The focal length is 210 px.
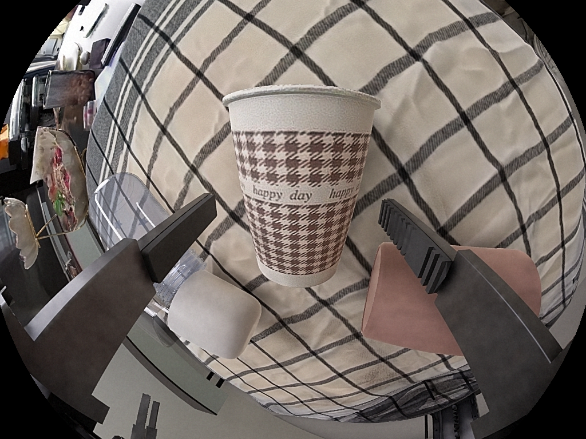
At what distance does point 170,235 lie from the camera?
60 mm

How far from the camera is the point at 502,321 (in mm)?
24

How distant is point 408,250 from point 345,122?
5.0 centimetres

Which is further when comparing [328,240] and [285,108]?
[328,240]

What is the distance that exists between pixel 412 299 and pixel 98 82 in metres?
0.662

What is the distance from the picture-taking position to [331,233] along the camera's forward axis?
92mm

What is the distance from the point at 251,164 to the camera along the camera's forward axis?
7.9 centimetres

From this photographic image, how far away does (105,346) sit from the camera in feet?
0.094

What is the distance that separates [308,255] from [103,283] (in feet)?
0.262

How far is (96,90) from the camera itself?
10.92 inches

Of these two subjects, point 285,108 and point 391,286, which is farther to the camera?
point 391,286

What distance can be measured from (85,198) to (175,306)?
46.0 centimetres

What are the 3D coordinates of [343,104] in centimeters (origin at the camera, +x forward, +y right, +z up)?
(6.2, 1.7, 3.9)

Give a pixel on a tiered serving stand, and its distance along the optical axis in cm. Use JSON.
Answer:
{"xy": [64, 160], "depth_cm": 23.5}

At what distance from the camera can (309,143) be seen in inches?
2.67

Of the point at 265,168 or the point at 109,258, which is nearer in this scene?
the point at 109,258

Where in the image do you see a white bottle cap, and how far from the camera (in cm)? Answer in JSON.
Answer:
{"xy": [203, 301], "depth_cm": 14.2}

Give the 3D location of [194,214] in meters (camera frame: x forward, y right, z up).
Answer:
(0.077, -0.039, 0.002)

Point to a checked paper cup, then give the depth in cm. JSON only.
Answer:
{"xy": [321, 127], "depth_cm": 6.5}

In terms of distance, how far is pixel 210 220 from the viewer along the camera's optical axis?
0.306 ft
